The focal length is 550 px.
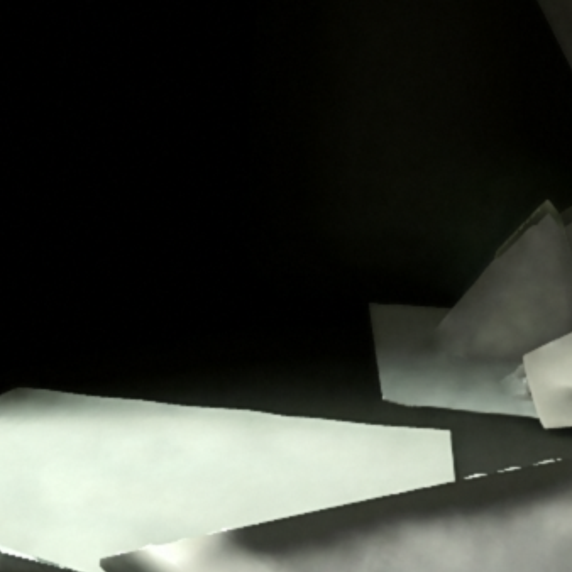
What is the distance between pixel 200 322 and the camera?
0.301m

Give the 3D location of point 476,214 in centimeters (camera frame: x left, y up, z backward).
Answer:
(-11.0, 3.8, -33.3)

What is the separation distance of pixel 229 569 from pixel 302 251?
0.946ft

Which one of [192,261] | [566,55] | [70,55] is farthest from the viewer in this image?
[192,261]

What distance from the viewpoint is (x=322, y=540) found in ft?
0.287

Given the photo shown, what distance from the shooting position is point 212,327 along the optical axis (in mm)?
290

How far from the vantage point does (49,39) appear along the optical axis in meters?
0.255

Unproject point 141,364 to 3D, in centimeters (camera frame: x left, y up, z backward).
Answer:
(6.2, -3.5, -22.9)

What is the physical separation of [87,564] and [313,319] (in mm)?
218

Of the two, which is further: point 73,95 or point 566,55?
point 566,55

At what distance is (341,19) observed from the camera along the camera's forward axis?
0.339 m

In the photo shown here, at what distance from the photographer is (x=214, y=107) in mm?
368

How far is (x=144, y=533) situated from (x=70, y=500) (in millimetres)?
26

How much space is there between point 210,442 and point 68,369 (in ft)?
0.327

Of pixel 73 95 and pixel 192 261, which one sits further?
pixel 192 261

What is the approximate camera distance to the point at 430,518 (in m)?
0.086

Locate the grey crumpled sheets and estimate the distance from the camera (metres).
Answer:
(561, 312), 0.222 metres

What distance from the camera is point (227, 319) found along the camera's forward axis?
30.9 cm
